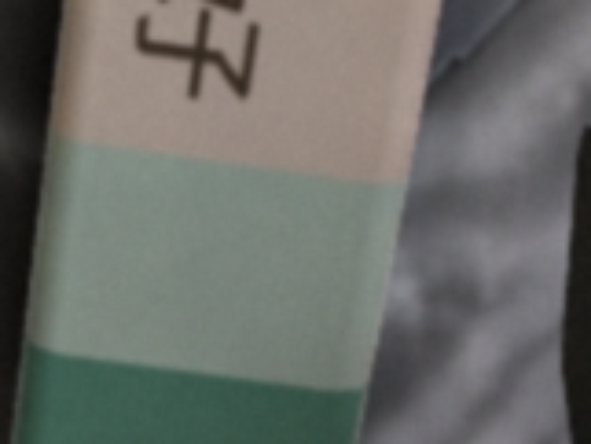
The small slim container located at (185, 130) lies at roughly 9.7 cm from the camera.
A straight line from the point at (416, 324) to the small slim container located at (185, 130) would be 2.4 cm long.
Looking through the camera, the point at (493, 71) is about 10.7 cm away.
